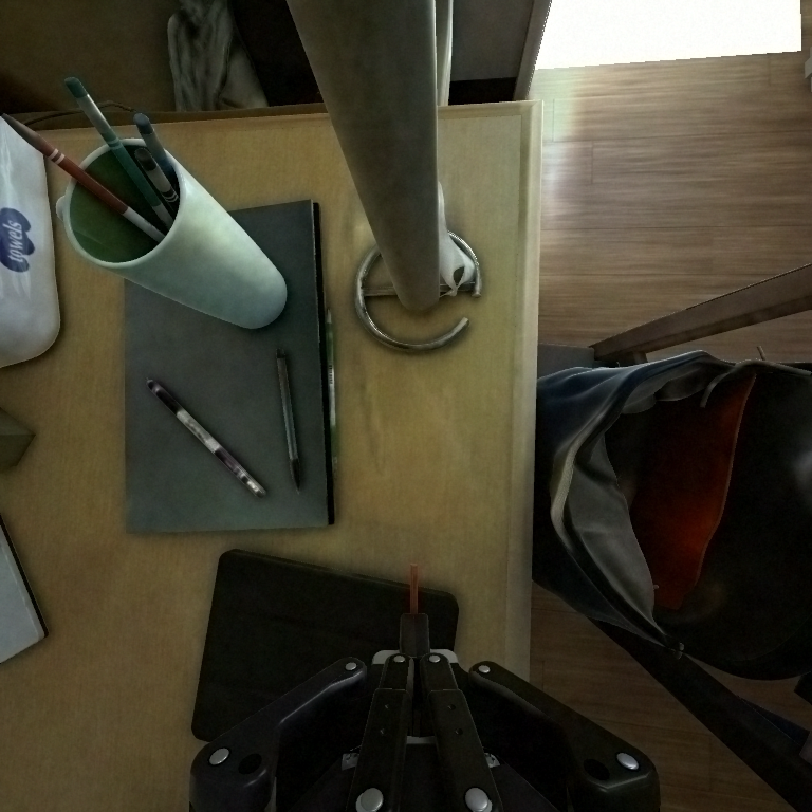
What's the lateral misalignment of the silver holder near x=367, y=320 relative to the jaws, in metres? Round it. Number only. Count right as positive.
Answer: -0.05
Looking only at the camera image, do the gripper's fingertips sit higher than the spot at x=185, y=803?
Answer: Yes.
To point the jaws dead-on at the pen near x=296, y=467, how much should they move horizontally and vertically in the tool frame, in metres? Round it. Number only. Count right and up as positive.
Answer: -0.11, 0.08
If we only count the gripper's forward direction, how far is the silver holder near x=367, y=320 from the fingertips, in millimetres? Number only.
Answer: 153
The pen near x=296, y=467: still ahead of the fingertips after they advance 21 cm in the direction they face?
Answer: No.
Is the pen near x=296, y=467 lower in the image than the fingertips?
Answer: No.
